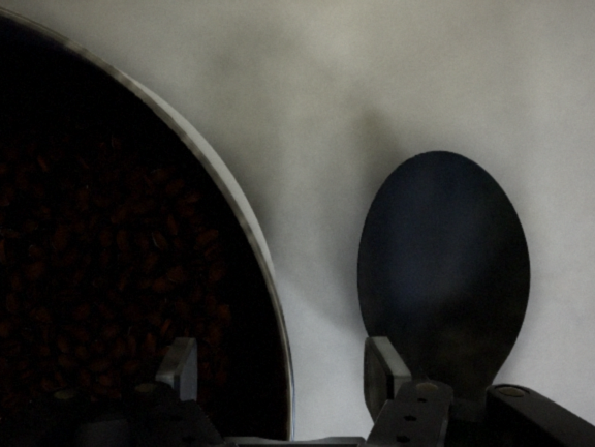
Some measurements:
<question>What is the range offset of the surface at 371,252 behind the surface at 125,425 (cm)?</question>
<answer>11.6 cm.</answer>
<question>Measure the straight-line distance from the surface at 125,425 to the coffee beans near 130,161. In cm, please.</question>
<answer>14.4 cm.</answer>
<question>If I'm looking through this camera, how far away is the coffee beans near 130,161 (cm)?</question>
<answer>25.9 cm.</answer>
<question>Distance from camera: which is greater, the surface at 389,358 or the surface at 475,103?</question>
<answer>The surface at 475,103.</answer>
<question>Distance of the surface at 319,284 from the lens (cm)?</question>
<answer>28.3 cm.</answer>
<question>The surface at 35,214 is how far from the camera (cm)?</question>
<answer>25.9 cm.</answer>
